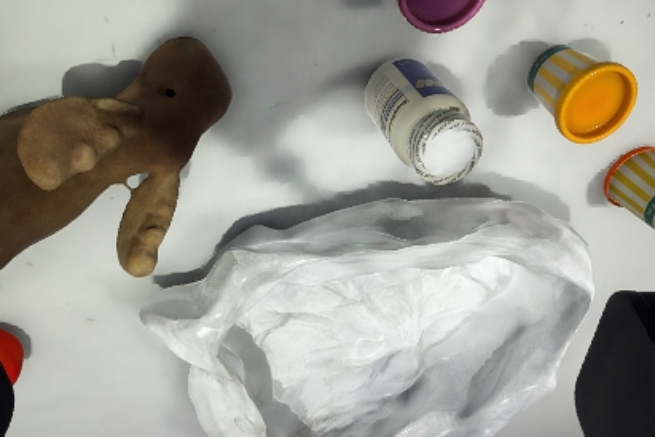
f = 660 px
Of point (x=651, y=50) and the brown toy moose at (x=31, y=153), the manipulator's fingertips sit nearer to the brown toy moose at (x=31, y=153).
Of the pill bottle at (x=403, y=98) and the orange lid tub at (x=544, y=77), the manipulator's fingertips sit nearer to the pill bottle.
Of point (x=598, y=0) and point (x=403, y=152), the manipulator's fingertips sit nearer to point (x=403, y=152).
